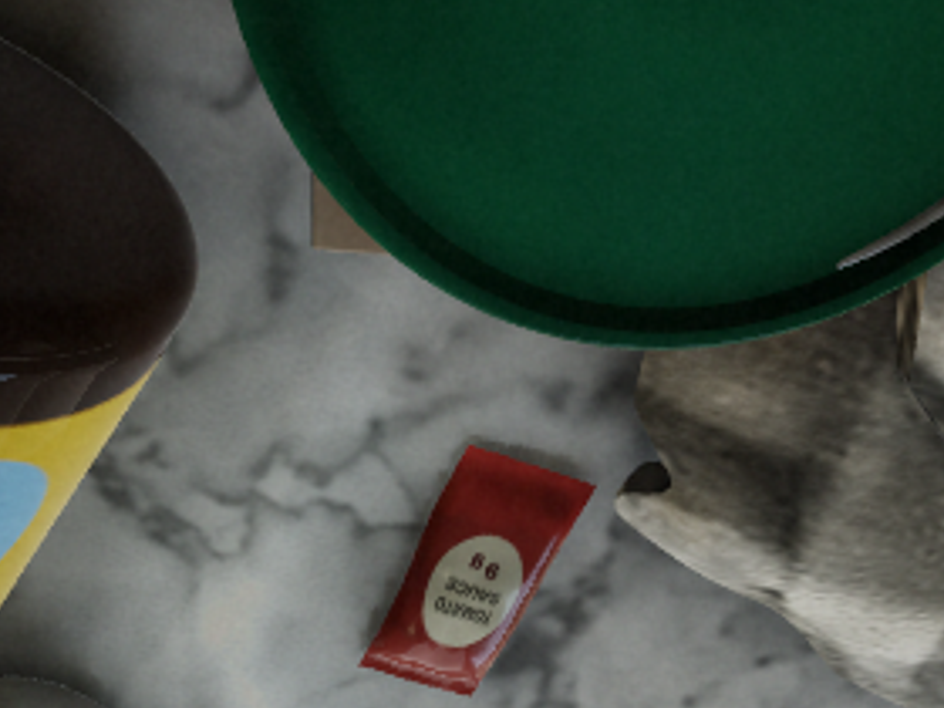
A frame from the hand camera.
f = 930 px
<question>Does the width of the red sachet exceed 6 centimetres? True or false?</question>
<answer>False.</answer>
